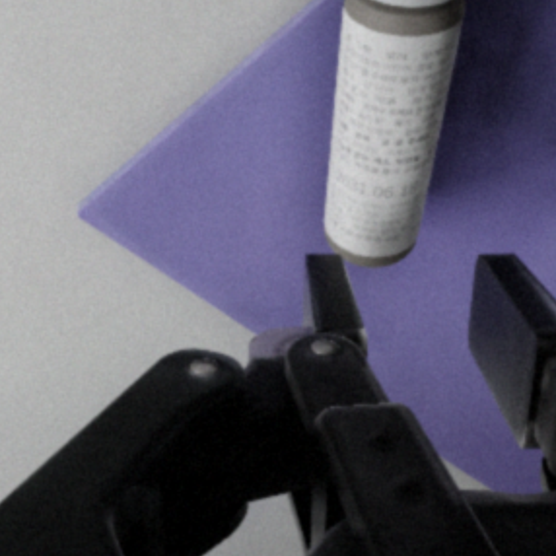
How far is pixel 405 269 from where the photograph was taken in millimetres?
226

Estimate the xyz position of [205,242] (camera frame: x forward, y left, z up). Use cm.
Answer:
(20.0, 1.8, 0.9)

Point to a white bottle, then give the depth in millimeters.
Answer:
(374,102), 155 millimeters

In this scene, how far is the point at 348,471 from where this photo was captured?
0.092 metres

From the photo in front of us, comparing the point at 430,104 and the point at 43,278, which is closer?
the point at 430,104

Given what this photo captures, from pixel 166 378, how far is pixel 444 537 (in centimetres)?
4.8

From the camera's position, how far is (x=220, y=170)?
18.5cm

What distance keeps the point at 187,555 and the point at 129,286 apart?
105 mm

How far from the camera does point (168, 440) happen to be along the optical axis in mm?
104

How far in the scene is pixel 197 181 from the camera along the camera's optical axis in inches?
7.31

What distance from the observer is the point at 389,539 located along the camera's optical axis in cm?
8.2

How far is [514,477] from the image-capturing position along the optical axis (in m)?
0.335

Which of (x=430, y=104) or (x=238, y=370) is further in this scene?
(x=430, y=104)

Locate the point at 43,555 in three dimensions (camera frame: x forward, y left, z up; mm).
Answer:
(84, 24, -29)

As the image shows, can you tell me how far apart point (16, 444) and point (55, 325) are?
57mm

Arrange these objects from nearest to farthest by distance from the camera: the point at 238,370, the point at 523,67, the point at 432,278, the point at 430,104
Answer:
the point at 238,370 < the point at 430,104 < the point at 523,67 < the point at 432,278

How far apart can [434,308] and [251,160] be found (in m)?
0.084

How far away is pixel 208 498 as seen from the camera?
0.398ft
